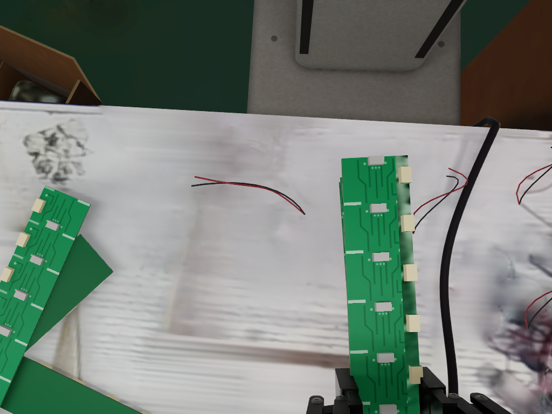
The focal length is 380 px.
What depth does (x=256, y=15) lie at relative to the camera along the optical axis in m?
0.73

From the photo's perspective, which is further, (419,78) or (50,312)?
(419,78)

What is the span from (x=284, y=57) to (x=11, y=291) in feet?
2.00

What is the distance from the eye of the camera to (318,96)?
0.70m

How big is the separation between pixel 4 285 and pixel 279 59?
1.987 ft

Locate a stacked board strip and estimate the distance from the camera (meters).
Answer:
(378,294), 0.176 meters

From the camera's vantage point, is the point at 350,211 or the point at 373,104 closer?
the point at 350,211

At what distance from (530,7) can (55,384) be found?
0.74 m

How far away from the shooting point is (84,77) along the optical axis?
738mm

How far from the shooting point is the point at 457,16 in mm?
712

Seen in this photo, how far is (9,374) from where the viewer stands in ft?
0.72

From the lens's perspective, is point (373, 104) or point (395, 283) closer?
point (395, 283)

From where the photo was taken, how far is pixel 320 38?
0.60 metres

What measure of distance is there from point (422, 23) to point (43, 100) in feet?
2.67

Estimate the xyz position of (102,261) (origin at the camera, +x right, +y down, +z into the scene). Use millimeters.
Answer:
(-102, 32, 226)

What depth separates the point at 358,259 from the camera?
17.8 cm

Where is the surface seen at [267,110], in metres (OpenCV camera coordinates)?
(-0.015, -0.177, 0.699)

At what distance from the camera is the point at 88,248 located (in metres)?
0.23
